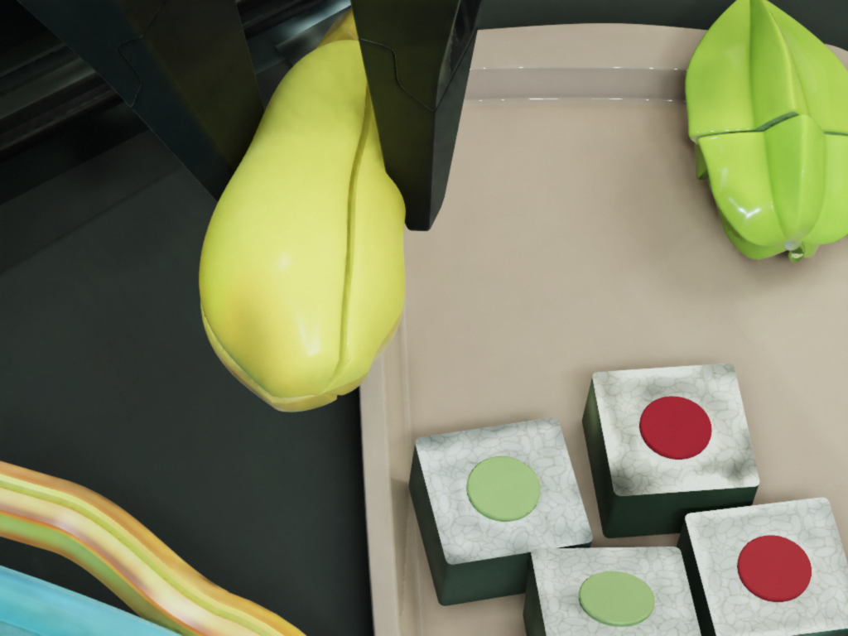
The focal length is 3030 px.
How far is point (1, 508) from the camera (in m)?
0.62
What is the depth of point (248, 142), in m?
0.53
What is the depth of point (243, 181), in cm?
50.4
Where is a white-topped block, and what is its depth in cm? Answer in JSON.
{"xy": [472, 546], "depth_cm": 74.0}
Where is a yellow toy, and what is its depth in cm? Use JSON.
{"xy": [338, 258], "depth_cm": 48.9}
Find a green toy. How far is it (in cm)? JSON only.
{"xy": [791, 186], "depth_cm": 79.4}
